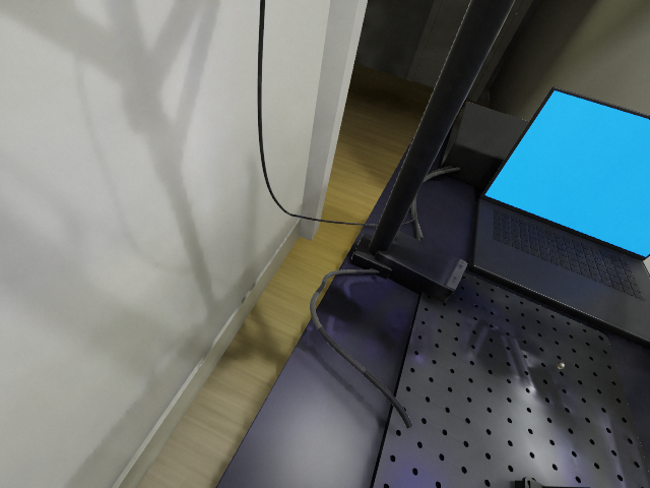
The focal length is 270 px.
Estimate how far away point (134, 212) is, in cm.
43.6
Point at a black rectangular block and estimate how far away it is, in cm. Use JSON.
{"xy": [415, 269], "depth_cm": 43.2}
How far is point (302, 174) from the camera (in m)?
1.189
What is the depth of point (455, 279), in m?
0.433
